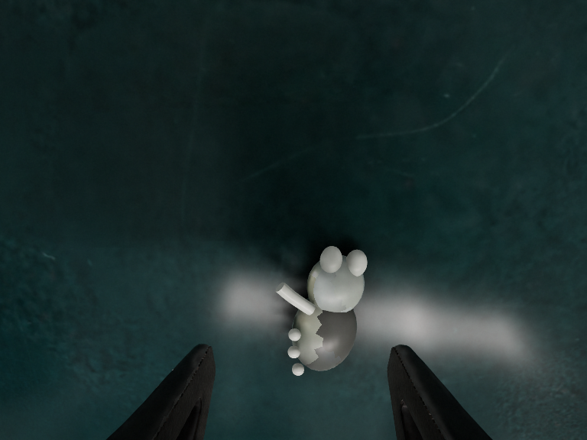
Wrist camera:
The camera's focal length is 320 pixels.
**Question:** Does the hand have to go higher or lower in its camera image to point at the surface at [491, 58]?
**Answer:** up

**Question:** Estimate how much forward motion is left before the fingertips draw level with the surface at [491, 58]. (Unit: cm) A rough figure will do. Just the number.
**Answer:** 7

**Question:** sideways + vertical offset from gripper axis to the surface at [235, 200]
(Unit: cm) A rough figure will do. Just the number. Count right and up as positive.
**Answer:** [-3, 3]

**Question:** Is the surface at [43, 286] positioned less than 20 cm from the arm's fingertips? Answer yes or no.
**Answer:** Yes.

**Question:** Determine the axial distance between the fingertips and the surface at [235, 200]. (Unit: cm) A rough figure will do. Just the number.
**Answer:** 5

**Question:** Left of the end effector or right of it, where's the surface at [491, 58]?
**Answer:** right

